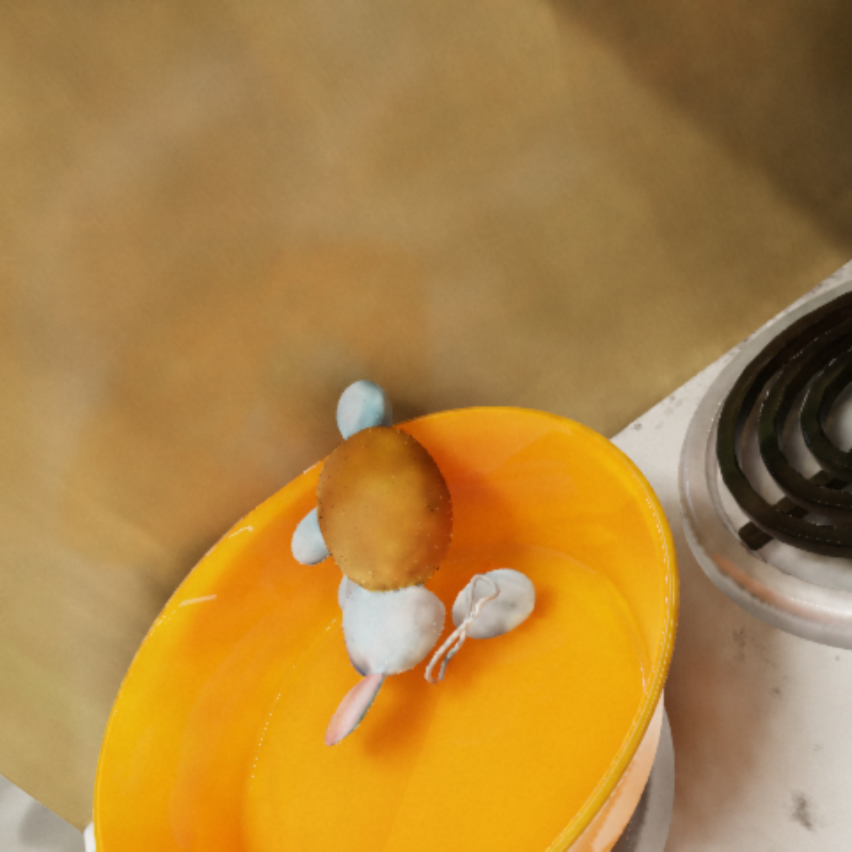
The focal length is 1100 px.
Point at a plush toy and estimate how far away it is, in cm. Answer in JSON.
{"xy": [389, 522], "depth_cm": 27.9}
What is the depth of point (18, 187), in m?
0.271
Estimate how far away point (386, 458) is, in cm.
28.5
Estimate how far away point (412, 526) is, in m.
0.280
